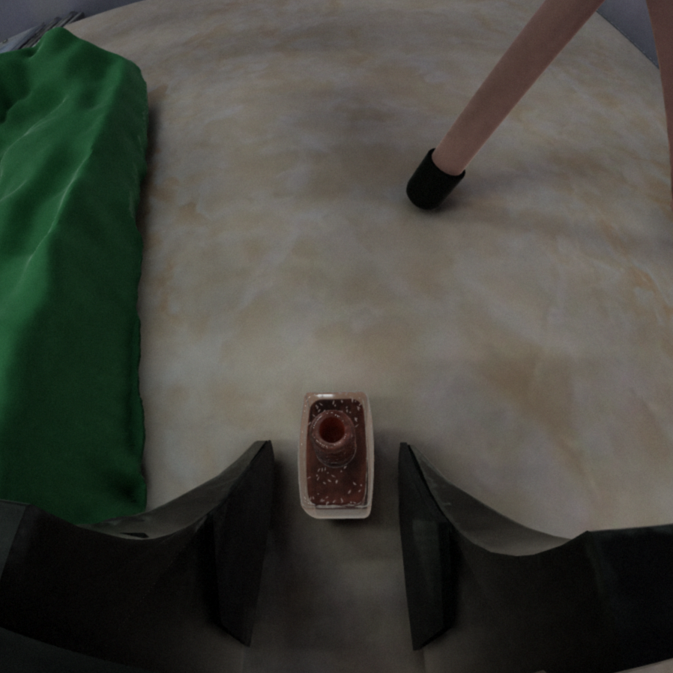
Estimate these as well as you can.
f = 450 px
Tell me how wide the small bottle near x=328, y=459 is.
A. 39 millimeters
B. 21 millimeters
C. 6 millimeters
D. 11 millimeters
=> B.
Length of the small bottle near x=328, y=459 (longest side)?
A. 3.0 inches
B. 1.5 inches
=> B.
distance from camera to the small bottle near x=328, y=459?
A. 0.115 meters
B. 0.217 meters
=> A.
